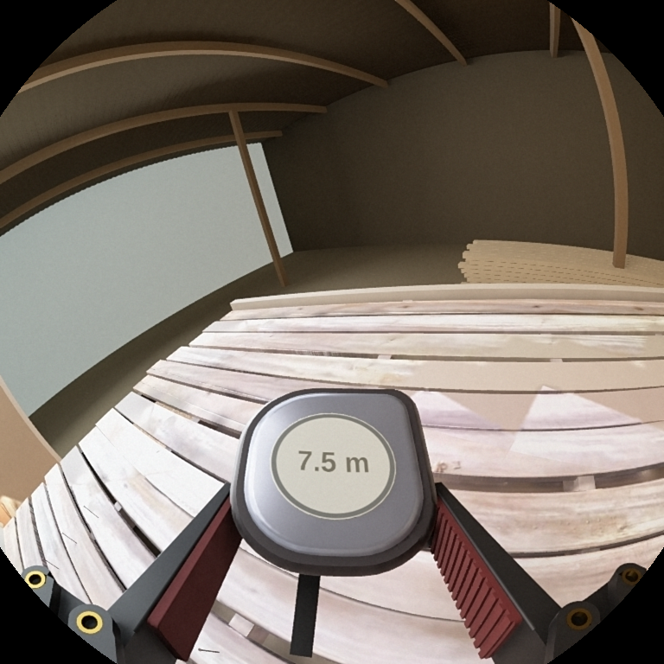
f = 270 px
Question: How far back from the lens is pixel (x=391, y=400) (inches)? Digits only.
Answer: 4.2

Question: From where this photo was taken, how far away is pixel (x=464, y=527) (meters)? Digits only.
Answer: 0.061

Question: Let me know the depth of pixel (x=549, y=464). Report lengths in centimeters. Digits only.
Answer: 22.5

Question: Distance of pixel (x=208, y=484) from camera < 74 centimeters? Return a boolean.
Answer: true

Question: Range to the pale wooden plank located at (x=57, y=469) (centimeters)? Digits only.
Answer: 36.9

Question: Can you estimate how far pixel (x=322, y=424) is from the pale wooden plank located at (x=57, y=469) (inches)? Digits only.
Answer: 31.7

